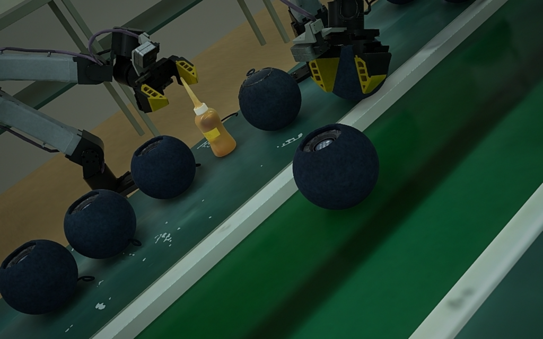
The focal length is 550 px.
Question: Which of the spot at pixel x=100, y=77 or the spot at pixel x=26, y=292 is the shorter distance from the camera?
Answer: The spot at pixel x=26, y=292

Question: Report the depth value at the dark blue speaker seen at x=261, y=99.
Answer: 108.4 centimeters

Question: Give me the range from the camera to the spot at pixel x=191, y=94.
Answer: 112.5 centimeters

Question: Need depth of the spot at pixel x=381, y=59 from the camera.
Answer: 84.3 centimeters

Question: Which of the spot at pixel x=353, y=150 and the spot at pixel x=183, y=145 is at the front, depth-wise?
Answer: The spot at pixel x=353, y=150

